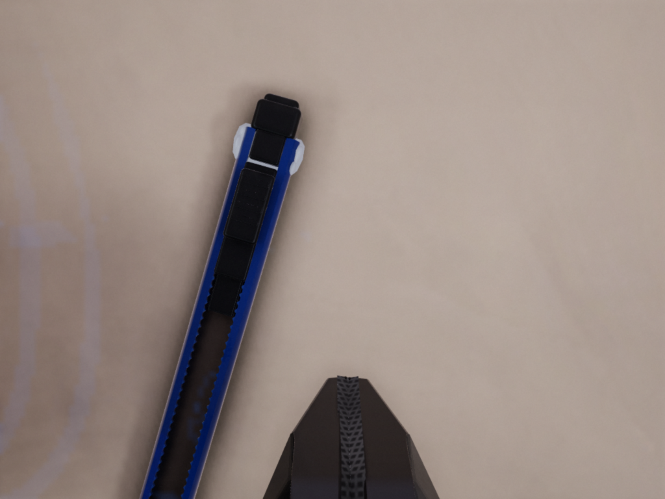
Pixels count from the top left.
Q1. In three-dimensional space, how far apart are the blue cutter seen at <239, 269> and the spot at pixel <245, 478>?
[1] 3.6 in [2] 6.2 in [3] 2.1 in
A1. 3

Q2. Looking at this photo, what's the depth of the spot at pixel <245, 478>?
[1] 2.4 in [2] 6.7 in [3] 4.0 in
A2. 2

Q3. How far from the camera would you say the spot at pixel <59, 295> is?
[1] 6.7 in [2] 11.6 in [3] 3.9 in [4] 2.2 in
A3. 1

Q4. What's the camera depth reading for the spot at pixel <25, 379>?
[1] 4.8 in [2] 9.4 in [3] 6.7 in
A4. 3

